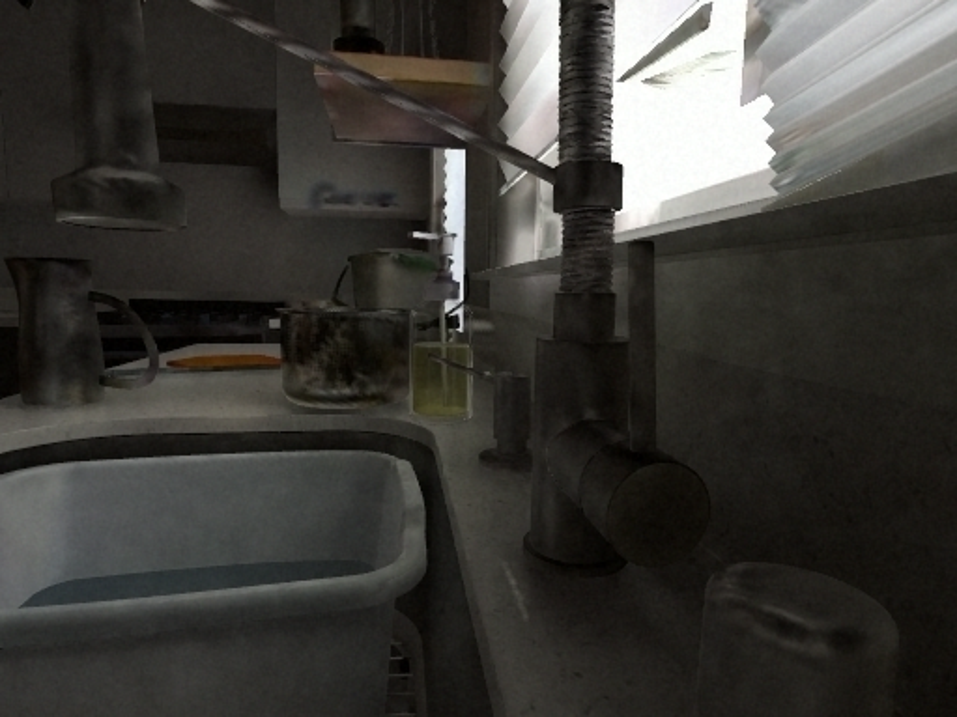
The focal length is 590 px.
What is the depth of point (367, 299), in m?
1.29
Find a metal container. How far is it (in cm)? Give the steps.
Pixel: (55, 361)
Edges: (75, 259), (93, 403)
Apparent span = √((93 − 75)² + (403 − 259)²) = 145 px
Real span ≈ 16.3 cm
Depth = focal length × real span / apparent span = 590 × 16.3 / 145 = 66.3 cm
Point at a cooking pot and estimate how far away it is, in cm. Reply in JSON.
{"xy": [348, 353], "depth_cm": 64.5}
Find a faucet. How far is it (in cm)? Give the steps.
Pixel: (582, 320)
Edges: (575, 576), (580, 207)
Apparent span = √((580 − 575)² + (576 − 207)²) = 369 px
Real span ≈ 18.0 cm
Depth = focal length × real span / apparent span = 590 × 18.0 / 369 = 28.8 cm
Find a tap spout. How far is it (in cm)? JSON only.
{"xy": [113, 189], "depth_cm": 24.2}
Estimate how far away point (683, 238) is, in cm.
28.5
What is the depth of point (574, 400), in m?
0.28
